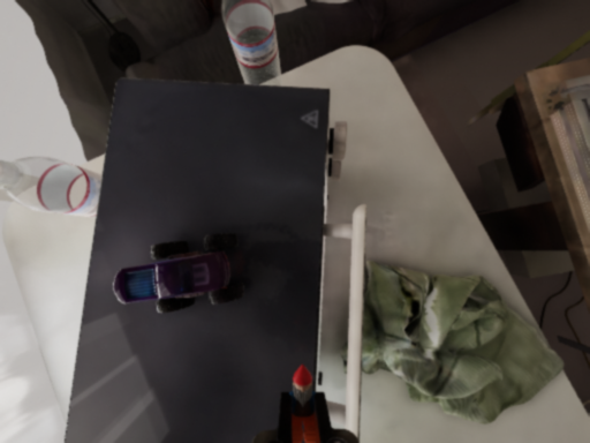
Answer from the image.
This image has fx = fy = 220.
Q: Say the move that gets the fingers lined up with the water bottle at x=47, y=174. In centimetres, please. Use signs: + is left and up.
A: (+27.2, +17.7)
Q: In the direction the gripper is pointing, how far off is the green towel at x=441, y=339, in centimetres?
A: 20.9
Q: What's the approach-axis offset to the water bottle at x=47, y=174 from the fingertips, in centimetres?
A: 8.2
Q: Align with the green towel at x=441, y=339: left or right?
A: right
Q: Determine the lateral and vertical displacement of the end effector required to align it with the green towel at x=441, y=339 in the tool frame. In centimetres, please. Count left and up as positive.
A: (-22.0, -4.0)
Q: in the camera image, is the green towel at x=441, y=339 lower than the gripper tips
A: no
